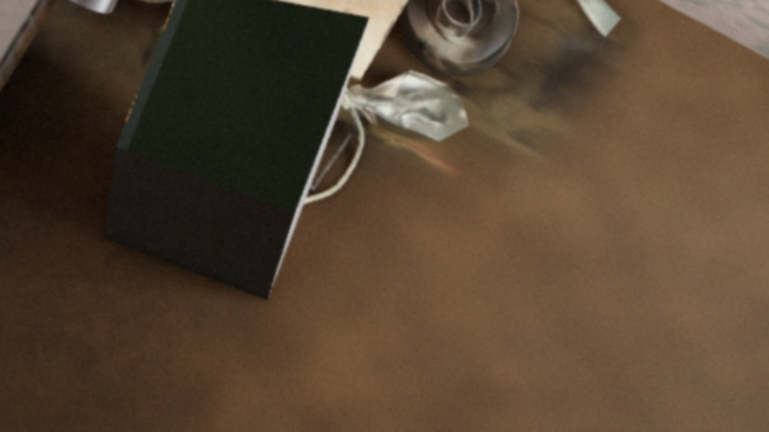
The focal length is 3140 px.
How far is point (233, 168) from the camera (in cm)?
408.2
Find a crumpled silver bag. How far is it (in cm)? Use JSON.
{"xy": [440, 118], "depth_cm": 452.0}
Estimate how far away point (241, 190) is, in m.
4.071
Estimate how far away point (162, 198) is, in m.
4.206
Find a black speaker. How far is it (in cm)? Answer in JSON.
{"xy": [224, 114], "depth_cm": 410.9}
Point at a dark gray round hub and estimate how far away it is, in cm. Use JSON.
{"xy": [446, 38], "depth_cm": 456.7}
